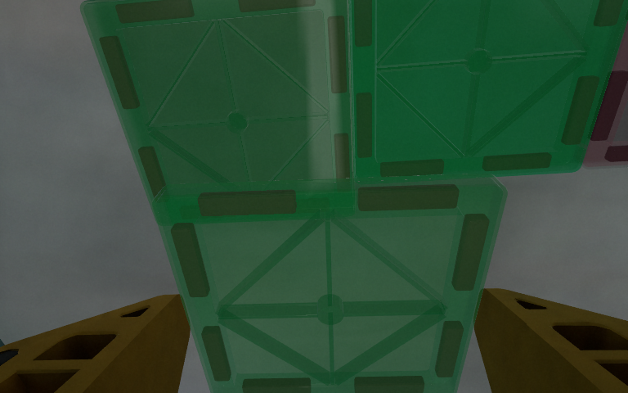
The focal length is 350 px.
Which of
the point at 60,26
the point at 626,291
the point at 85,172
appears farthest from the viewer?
the point at 626,291

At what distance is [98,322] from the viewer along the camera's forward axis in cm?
7.7

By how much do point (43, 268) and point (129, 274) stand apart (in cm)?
3.7

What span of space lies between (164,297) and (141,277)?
7.7cm

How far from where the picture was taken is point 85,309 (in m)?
0.17

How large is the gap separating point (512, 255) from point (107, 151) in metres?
0.16

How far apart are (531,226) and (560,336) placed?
8.2cm

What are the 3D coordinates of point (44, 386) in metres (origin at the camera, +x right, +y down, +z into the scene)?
(-0.047, 0.033, 0.061)

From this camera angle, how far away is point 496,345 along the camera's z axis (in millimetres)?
84

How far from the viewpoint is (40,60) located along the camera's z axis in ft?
0.36

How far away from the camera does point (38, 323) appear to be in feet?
0.56

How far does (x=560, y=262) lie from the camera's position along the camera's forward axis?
0.14m

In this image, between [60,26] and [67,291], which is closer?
[60,26]

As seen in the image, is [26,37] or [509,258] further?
[509,258]

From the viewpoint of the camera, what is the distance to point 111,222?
141 mm

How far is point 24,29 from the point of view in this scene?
0.11m

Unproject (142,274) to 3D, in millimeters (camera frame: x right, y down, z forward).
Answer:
(-75, 34, 154)
